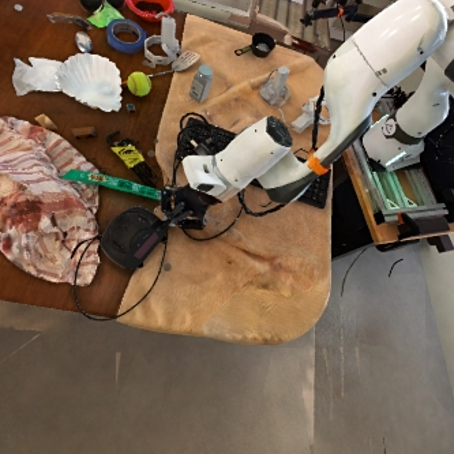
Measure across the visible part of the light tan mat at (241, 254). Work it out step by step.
Real size ~ 47.8 cm
Endpoints: (151, 253), (331, 256)
Size in pixels = sqrt((331 - 151)**2 + (256 - 253)**2) = 180 px
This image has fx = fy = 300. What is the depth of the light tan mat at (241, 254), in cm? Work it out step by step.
Distance = focal length * real size / size in pixels = 300 * 47.8 / 180 = 79.7 cm
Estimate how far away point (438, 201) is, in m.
1.07
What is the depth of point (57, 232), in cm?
64.5
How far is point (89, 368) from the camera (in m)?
1.24
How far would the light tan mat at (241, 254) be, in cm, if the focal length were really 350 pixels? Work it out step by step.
Distance = focal length * real size / size in pixels = 350 * 47.8 / 180 = 92.9 cm
